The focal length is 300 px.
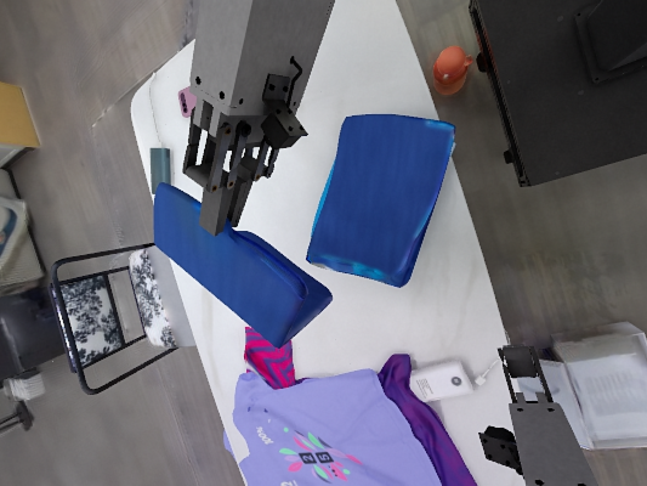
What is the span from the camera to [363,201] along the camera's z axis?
0.67m

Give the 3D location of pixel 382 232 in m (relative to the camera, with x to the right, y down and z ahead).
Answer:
(0.125, -0.023, 0.657)

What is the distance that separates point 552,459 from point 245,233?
509 millimetres

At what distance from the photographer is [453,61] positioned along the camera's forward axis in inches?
41.04

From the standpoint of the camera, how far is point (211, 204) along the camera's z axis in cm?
27.8

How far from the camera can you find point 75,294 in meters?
1.20

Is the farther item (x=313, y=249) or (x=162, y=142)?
(x=162, y=142)

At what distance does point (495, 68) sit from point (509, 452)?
91.7cm

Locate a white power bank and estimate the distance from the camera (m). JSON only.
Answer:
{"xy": [433, 385], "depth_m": 0.702}

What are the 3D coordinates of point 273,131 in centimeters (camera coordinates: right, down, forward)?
(-3.9, -8.6, 23.0)

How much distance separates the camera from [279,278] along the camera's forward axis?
30.7 centimetres

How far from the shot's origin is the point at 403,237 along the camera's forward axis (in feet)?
2.13

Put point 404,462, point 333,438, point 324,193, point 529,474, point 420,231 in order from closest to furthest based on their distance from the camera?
point 529,474, point 420,231, point 324,193, point 404,462, point 333,438

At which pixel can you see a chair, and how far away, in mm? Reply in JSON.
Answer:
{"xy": [91, 293], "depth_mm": 1259}

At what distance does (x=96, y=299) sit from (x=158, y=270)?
273 mm

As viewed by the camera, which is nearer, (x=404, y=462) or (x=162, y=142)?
(x=404, y=462)

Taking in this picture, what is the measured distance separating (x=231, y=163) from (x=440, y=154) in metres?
0.49

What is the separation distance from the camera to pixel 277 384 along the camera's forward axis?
0.89 metres

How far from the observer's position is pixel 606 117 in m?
0.77
